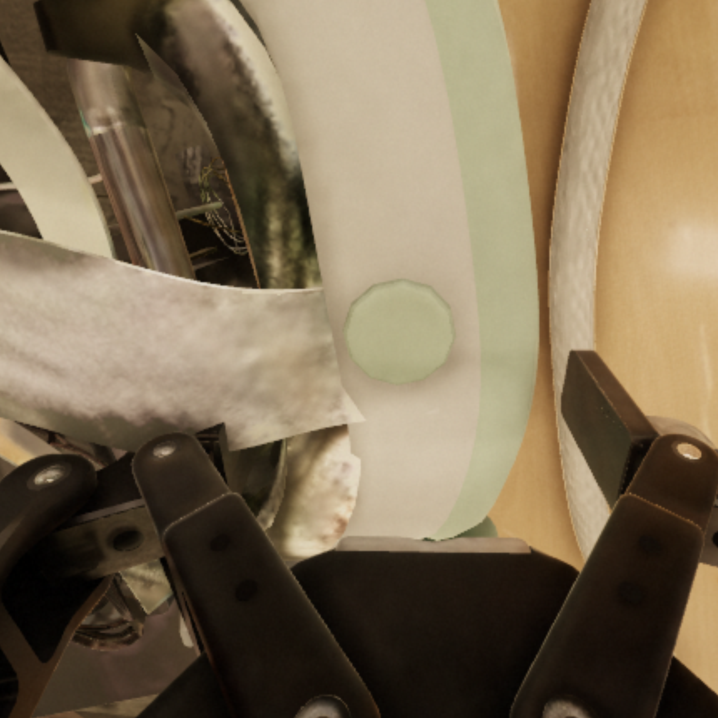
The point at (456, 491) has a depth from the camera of 5.5 inches.
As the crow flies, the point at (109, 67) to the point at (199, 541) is 8.3 inches.
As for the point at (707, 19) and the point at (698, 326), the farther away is the point at (698, 326).
